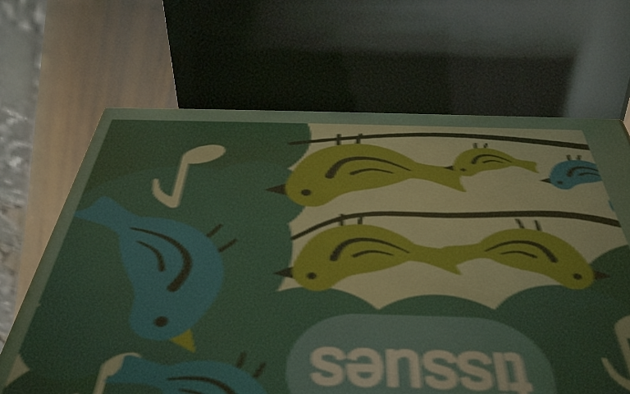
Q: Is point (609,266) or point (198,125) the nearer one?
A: point (609,266)
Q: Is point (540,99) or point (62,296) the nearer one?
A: point (62,296)
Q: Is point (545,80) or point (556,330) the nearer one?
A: point (556,330)
